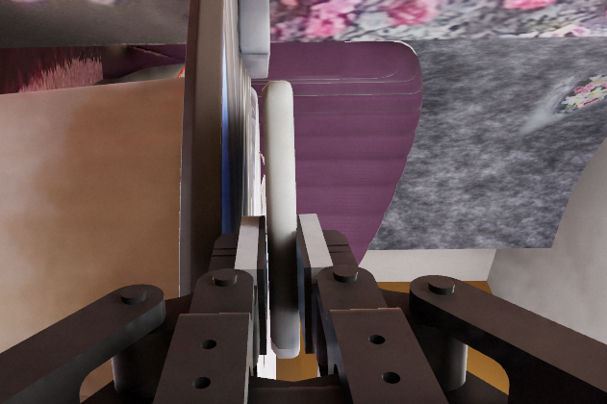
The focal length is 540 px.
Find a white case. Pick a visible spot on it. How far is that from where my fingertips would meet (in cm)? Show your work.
Where the fingertips would meet: at (280, 256), depth ~ 15.2 cm
White case: at (273, 94), depth ~ 13.9 cm
Forward = object depth - fingertip depth = 13.9 - 15.2 = -1.3 cm
Right of the fingertips ~ -0.2 cm
Down from the fingertips ~ -4.4 cm
Straight-line distance = sqrt(forward**2 + right**2 + down**2) = sqrt((-1.3)**2 + (-0.2)**2 + (-4.4)**2) = 4.6 cm
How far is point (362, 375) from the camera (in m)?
0.074
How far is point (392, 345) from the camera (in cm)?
8.1
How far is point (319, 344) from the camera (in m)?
0.114
